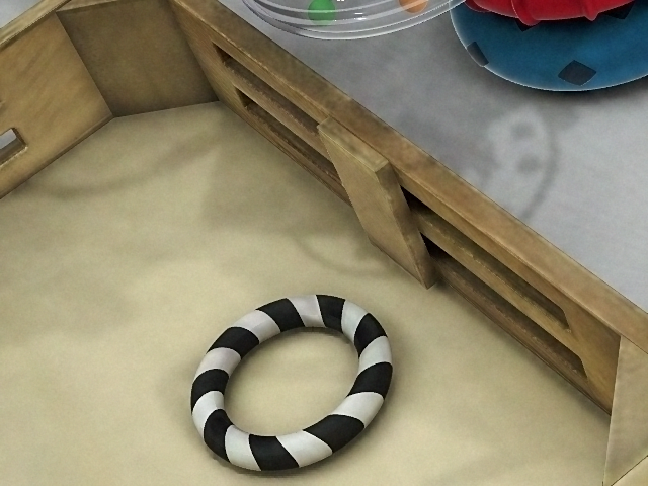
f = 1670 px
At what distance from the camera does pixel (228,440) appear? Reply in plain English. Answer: 18.3 inches from the camera.
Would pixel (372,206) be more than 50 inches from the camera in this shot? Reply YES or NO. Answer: NO
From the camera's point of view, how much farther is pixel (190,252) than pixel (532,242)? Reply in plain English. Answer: I'd say 4.5 inches.
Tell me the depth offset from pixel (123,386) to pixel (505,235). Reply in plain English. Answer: That's about -3.2 inches.
